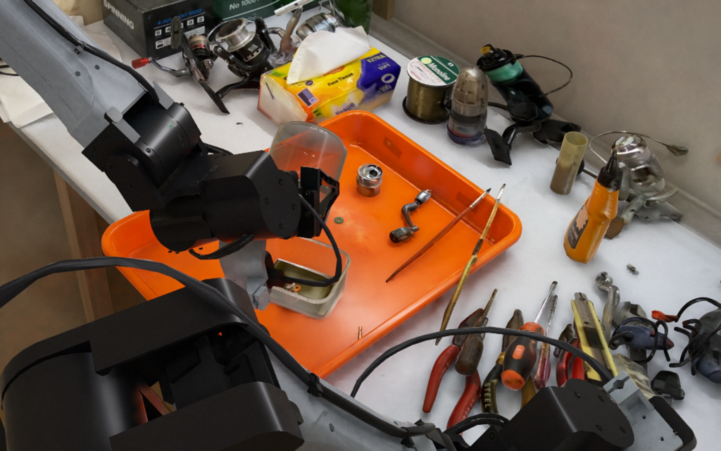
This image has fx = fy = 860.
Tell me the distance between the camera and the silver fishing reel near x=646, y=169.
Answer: I'd estimate 104.3 cm.
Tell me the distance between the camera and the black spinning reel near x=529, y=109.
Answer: I'd estimate 113.3 cm.
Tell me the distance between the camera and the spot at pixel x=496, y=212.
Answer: I'd estimate 100.7 cm.
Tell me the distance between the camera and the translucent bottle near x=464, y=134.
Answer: I'd estimate 116.2 cm.
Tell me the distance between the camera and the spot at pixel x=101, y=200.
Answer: I'd estimate 104.5 cm.
